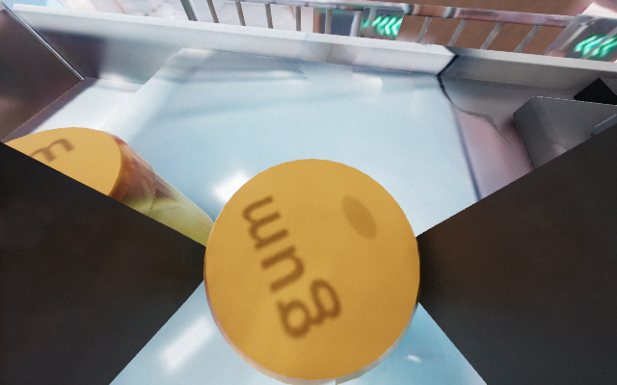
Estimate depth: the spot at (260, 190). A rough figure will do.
approximately 0.06 m
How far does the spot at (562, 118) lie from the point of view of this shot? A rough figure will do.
approximately 0.17 m
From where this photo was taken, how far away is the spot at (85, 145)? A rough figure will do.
approximately 0.07 m
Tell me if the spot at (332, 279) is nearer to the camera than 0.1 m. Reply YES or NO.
YES
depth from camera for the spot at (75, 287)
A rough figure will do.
approximately 0.03 m
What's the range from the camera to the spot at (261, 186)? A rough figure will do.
approximately 0.06 m
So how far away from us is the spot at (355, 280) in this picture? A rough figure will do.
approximately 0.05 m
